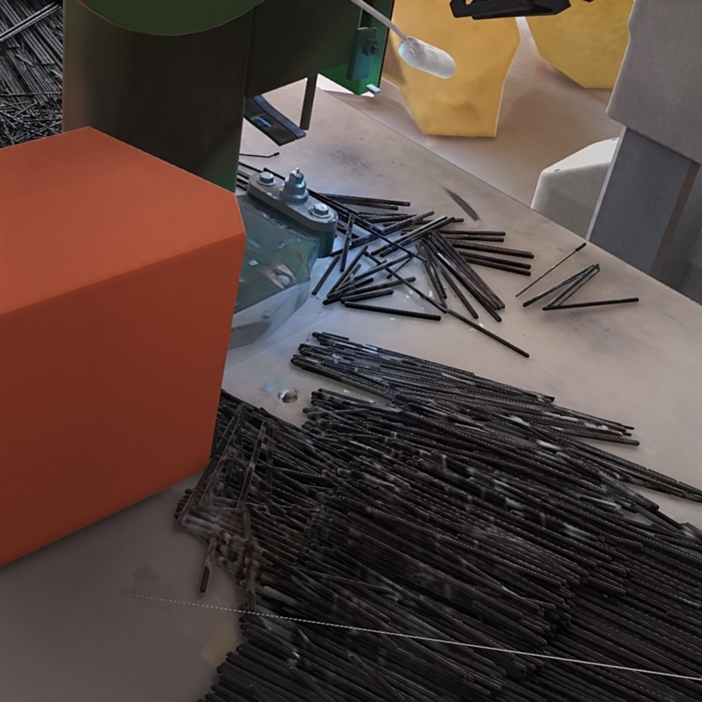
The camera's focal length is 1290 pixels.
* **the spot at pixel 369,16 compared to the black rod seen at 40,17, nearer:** The spot at pixel 369,16.
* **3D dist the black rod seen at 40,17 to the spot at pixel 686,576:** 812 millimetres.
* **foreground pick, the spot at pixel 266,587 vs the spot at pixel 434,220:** The spot at pixel 266,587.
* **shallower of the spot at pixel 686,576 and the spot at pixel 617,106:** The spot at pixel 686,576.
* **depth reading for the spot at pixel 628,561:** 830 millimetres.
